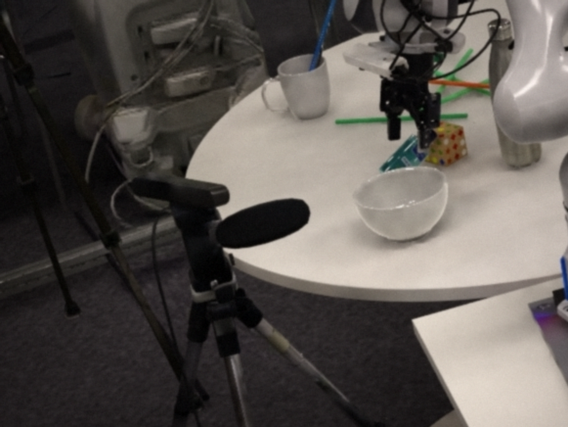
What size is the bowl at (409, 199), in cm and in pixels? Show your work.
Physical span ≈ 14.4 cm
Edges: (355, 204), (445, 204)
Span in pixels = 445 − 355 = 90 px
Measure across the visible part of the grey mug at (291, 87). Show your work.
Physical span ≈ 12.6 cm
Edges: (262, 87), (331, 87)
Span in pixels = 331 − 262 = 69 px
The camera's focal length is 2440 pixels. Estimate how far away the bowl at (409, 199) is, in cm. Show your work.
Distance from the camera = focal length × physical span / span in pixels = 2440 × 14.4 / 90 = 390.4 cm
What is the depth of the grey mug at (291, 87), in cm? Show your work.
Distance from the camera = focal length × physical span / span in pixels = 2440 × 12.6 / 69 = 445.6 cm
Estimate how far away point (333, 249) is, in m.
3.957
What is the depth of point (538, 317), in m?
3.591
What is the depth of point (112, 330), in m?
5.498
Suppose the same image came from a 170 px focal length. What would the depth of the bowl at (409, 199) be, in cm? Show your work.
Distance from the camera = focal length × physical span / span in pixels = 170 × 14.4 / 90 = 27.2 cm
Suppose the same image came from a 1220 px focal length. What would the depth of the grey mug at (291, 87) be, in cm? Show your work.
Distance from the camera = focal length × physical span / span in pixels = 1220 × 12.6 / 69 = 222.8 cm
